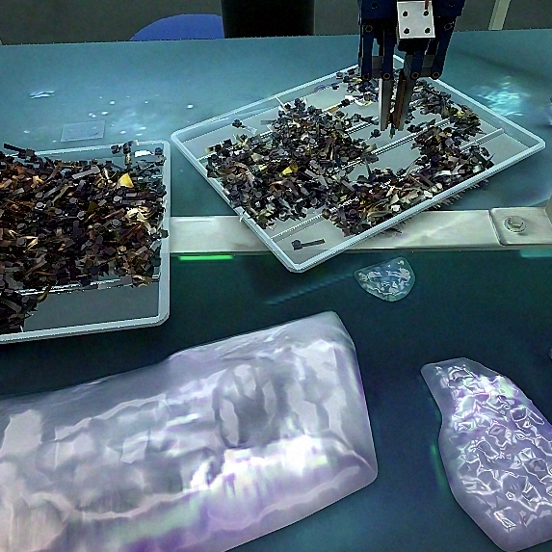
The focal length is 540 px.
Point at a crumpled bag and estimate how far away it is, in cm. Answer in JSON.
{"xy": [505, 483], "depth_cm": 32.4}
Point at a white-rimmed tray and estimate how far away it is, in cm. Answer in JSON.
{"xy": [77, 315], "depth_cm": 42.1}
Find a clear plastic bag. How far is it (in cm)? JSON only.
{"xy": [225, 446], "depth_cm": 34.3}
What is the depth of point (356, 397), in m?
0.37
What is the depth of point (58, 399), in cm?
37.6
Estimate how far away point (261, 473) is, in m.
0.33
